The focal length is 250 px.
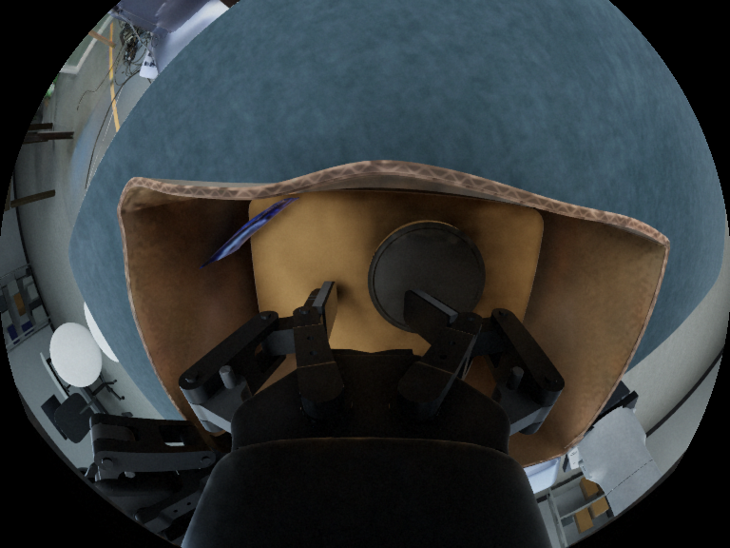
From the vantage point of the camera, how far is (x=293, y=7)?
144 mm

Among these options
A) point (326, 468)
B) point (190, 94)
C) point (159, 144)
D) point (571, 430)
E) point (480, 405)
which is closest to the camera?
point (326, 468)

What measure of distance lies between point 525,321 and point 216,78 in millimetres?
377

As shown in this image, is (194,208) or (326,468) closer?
(326,468)

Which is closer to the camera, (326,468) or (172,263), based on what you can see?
(326,468)

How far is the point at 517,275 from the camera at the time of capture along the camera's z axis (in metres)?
0.151

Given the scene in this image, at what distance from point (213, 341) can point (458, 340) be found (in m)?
0.149

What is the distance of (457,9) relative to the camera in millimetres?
133

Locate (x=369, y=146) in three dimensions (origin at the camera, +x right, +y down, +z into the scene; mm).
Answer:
(4, -107, 194)

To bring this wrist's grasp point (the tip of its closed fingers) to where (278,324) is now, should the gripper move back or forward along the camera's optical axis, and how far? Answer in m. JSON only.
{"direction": "back", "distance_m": 0.045}

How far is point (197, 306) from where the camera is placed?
0.128 m

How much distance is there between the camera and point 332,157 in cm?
20.0

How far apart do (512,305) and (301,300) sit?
0.151 metres

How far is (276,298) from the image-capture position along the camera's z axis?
0.579ft

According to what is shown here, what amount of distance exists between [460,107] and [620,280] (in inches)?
7.01

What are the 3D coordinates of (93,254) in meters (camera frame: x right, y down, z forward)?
(-0.515, -0.037, 0.279)

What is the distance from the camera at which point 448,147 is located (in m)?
0.187

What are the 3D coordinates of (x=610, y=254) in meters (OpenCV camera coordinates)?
(0.124, -0.010, 0.084)

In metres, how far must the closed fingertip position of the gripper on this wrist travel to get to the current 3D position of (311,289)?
0.044

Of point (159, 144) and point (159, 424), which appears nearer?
point (159, 424)

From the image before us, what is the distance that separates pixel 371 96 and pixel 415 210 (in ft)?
0.394

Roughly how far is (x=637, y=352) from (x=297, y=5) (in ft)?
2.178

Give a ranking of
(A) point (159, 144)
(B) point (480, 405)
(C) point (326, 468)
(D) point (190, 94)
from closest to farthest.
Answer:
(C) point (326, 468) < (B) point (480, 405) < (D) point (190, 94) < (A) point (159, 144)

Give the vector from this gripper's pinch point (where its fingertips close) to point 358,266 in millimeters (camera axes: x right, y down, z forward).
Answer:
(-8, -20, 5)

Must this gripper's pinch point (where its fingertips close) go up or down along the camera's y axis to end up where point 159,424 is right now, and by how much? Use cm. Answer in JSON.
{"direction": "down", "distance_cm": 5.5}

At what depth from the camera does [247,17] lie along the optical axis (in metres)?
0.148

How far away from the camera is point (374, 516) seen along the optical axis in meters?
0.019
